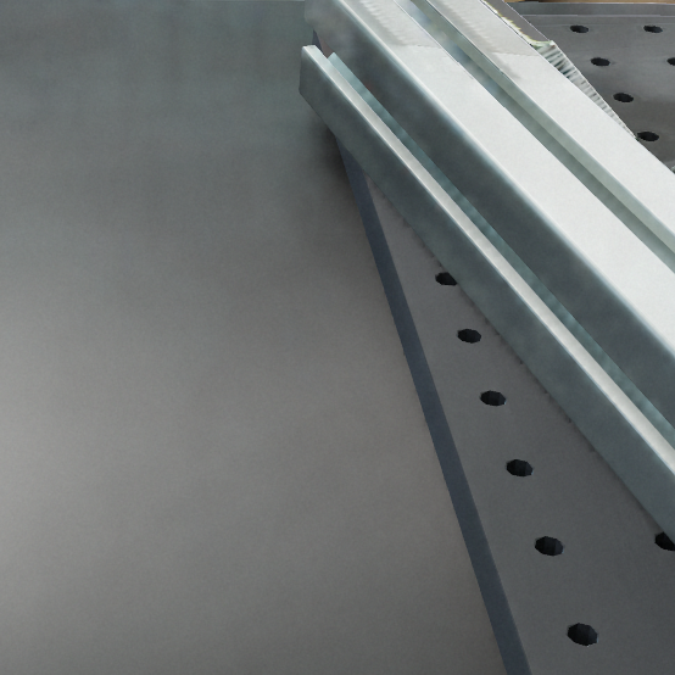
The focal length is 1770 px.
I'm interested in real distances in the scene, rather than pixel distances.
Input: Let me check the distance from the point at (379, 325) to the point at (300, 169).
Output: 8.2 cm
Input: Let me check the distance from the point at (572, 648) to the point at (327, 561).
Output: 5.8 cm
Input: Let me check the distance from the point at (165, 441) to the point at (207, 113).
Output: 16.3 cm
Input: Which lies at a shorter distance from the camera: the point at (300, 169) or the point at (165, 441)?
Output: The point at (165, 441)
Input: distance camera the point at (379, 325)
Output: 44.3 cm
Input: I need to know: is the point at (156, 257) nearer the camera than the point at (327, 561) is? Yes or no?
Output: No
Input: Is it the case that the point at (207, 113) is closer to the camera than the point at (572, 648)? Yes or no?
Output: No
